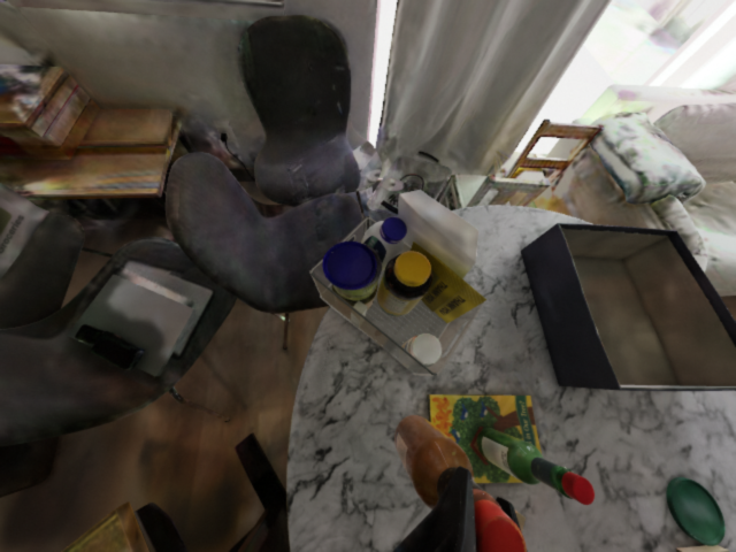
Depth to the chair @ (284, 81), please. (Unit: centimetres) Digits only.
Answer: 97.2
Depth to the shut laptop @ (124, 309), please. (Unit: centimetres) Digits only.
Answer: 72.6
Depth to the surface at (535, 323), please. (Unit: centimetres) Digits only.
Answer: 51.8
Depth to the surface at (505, 490), please. (Unit: centimetres) Digits only.
Answer: 39.7
Depth to the surface at (361, 148), please. (Unit: centimetres) Digits only.
Answer: 106.3
Depth to the surface at (403, 523), please. (Unit: centimetres) Digits only.
Answer: 37.0
Find the distance between the surface at (300, 270) and the camera. (Unit: centimetres) Digits only.
Answer: 87.0
